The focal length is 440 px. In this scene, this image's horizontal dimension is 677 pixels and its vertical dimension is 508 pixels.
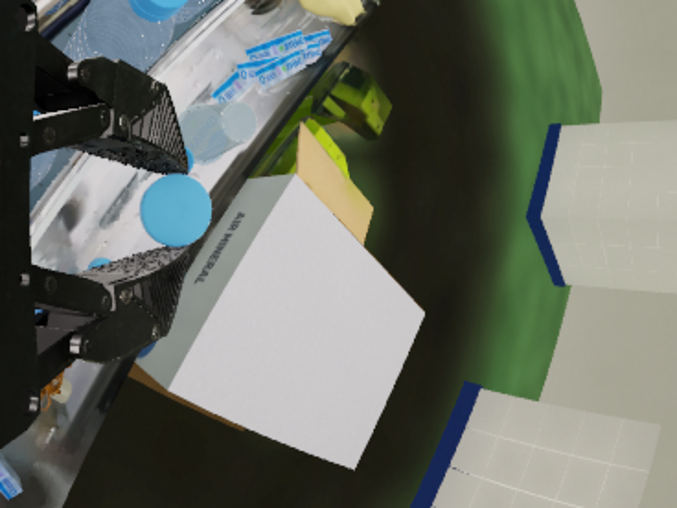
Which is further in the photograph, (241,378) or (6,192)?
(241,378)

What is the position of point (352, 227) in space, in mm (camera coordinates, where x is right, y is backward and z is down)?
(18, -562, -34)

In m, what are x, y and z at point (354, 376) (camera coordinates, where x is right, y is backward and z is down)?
(0.019, -0.544, 0.156)

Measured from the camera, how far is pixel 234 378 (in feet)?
1.374

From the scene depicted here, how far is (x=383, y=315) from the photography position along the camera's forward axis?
57.7 centimetres

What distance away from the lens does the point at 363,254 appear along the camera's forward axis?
0.541 meters

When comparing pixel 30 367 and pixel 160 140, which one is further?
pixel 160 140

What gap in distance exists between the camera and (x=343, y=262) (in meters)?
0.517

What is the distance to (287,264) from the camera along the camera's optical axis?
45.9 cm

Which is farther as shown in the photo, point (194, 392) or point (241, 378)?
point (241, 378)

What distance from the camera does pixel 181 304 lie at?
0.441 meters

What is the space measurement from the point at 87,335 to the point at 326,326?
410 mm

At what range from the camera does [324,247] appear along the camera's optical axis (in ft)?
1.622

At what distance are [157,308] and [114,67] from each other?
0.275ft

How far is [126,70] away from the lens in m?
0.116

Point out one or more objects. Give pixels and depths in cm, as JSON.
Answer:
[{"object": "white carton box", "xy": [337, 350], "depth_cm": 52.0}, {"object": "loose blue cap", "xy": [164, 207], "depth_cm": 17.9}]

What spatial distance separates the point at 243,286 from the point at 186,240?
241mm

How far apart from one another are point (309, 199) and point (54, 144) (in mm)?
390
